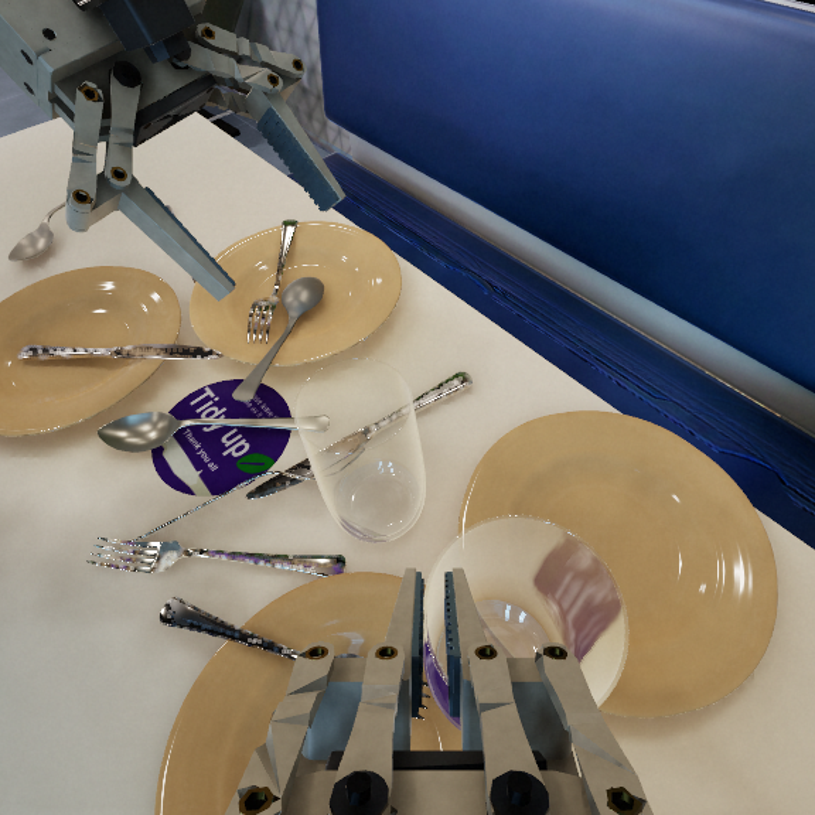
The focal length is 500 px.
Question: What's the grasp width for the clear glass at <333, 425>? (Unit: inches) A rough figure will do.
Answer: 3 inches

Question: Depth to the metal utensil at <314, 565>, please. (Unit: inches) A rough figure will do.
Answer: 15 inches

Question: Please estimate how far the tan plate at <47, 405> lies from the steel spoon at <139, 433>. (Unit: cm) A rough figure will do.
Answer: 9 centimetres

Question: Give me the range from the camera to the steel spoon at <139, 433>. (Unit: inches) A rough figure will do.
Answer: 18 inches

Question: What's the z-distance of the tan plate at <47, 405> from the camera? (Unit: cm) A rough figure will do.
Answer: 47 centimetres

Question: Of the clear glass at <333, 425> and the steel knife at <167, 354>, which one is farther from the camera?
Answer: The steel knife

